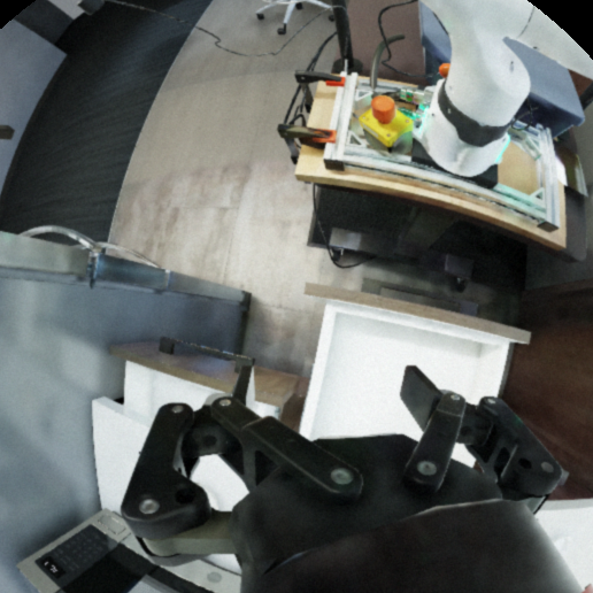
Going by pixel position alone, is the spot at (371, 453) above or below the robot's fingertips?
The spot at (371, 453) appears below the robot's fingertips in the photo.
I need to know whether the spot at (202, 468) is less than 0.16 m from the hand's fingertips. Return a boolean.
False
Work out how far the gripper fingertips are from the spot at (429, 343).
From the end effector fingertips to the spot at (429, 343) it is 0.40 m.
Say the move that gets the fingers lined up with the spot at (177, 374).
In the plane at right angles to the fingers, the tool must move to align with the spot at (177, 374) by 0.21 m to the left and 0.15 m down.
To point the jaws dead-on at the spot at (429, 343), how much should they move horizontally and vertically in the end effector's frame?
To center the spot at (429, 343) on the tool axis, the gripper moves 0.25 m to the right and 0.09 m down.
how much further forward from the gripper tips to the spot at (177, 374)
The remaining forward travel before the fingers are even with the spot at (177, 374) is 0.29 m.
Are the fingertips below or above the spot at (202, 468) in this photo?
In the photo, the fingertips are above the spot at (202, 468).
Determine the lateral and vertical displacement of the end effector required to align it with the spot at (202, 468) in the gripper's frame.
Aligning the claw with the spot at (202, 468) in the gripper's frame takes 0.16 m to the left and 0.28 m down.
